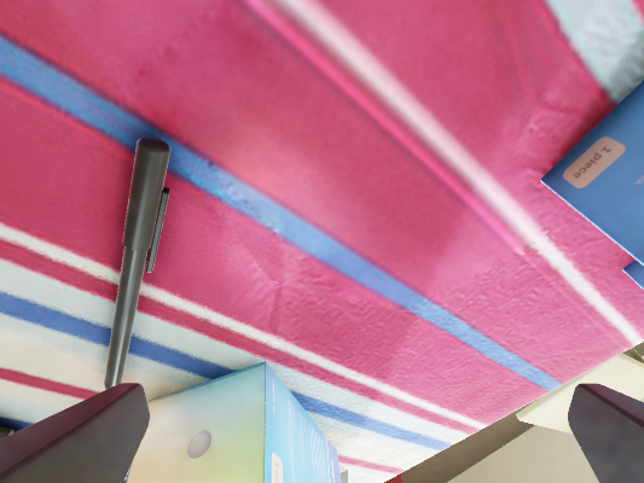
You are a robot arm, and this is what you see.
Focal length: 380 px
Give me the direct distance from the dark grey pen located at (139, 239) to point (419, 373). Answer in centimeters. Answer: Roughly 16.7 centimetres.
Which is the far one, point (267, 281) or the dark grey pen located at (139, 239)? Answer: Point (267, 281) is the more distant one.
camera distance: point (422, 256) less than point (582, 81)? Answer: No.
How far away from the viewer does point (419, 373) sit in centimeters? Answer: Estimated at 22.0 centimetres.
Depth-wise, point (155, 54) or point (555, 207): which comes first? Answer: The nearer one is point (155, 54).
What's the range from the camera to point (261, 440) in centimeters? Answer: Roughly 16.2 centimetres.
